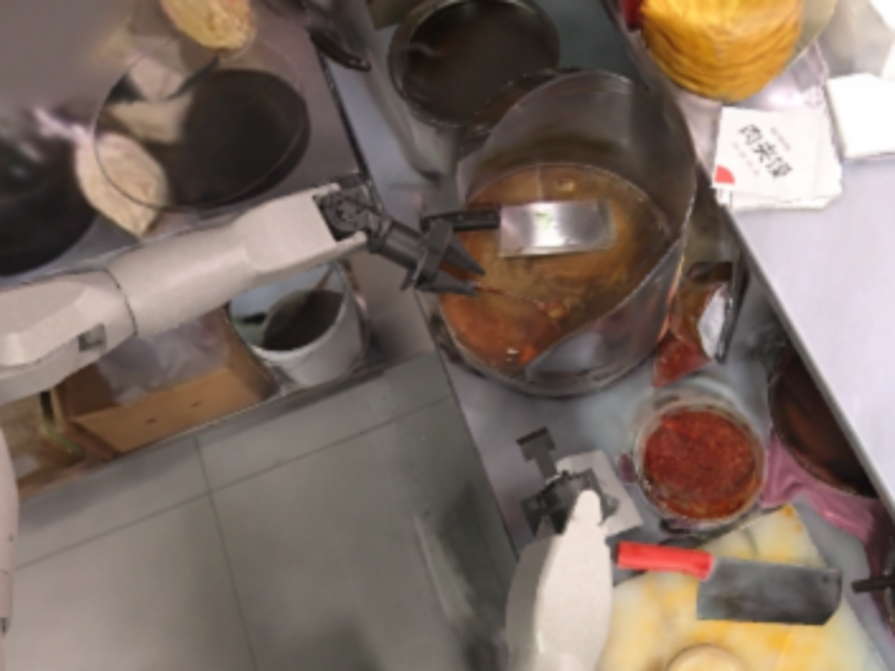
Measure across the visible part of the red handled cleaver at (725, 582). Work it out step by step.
Actual span: about 8.2 cm
Opposite edges: (721, 620), (729, 557)
Span in pixels = sqrt((729 - 721)^2 + (620 - 557)^2) = 64 px
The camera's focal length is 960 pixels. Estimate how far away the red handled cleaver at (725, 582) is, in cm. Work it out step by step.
Depth = focal length * actual span / span in pixels = 960 * 8.2 / 64 = 123.0 cm
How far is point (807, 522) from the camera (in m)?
1.344
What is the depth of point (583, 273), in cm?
142.9
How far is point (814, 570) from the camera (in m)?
1.286
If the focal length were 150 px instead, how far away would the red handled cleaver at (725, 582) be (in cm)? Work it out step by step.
Depth = focal length * actual span / span in pixels = 150 * 8.2 / 64 = 19.2 cm
